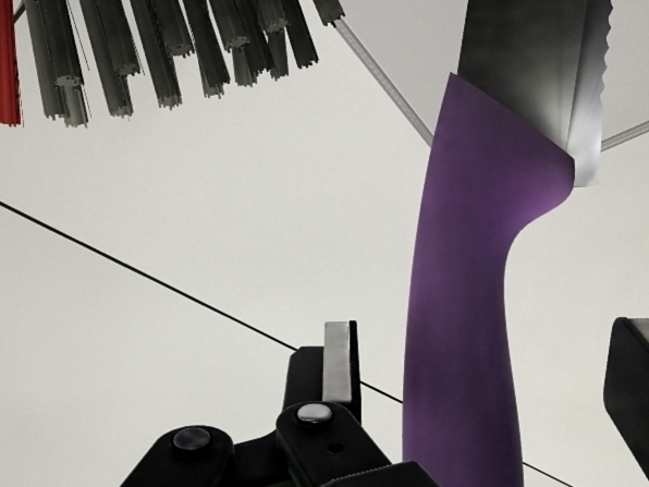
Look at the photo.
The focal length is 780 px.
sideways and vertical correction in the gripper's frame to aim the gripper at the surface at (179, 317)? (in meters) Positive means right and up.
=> [-0.144, -0.135]
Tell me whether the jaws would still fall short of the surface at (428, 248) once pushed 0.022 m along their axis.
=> nope
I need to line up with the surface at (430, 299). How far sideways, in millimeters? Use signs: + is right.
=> -10
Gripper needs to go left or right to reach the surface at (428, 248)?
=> left
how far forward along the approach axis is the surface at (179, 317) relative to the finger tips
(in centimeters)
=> 34.4
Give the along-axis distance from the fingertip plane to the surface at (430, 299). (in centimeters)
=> 0.5
